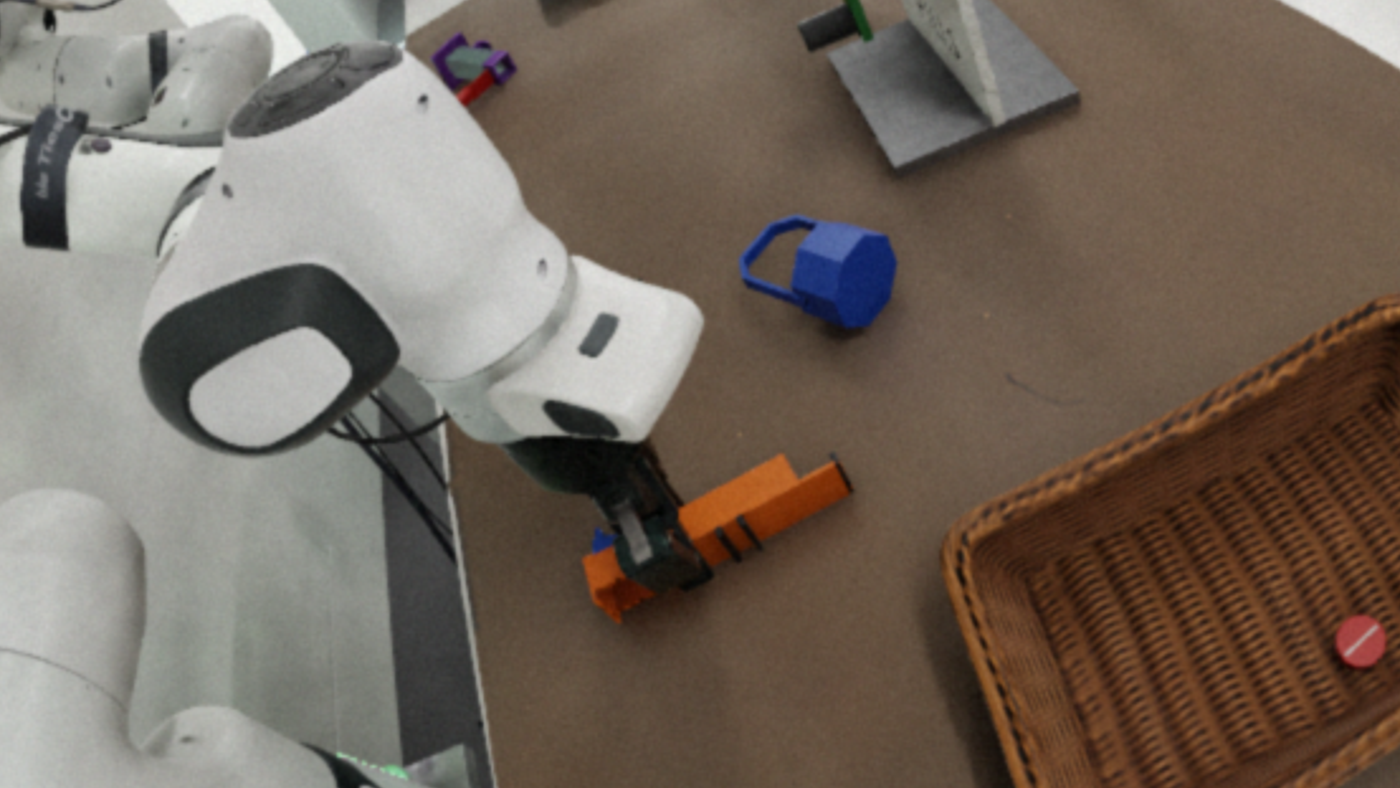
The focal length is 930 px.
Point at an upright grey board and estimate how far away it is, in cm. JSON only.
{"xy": [953, 79], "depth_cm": 70.4}
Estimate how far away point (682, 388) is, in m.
0.654
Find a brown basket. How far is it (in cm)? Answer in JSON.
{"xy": [1079, 591], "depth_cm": 41.4}
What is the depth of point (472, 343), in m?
0.368
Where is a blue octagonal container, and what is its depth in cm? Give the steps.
Location: (836, 272)
Edge pixels: (805, 312), (830, 223)
Apparent size = sqrt((830 - 805)**2 + (312 - 223)**2) = 92 px
Actual size ~ 6.1 cm
Depth = focal length * actual size / apparent size = 930 * 6.1 / 92 = 61.7 cm
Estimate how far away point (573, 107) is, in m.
1.005
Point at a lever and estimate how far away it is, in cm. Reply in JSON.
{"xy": [816, 36], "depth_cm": 61.9}
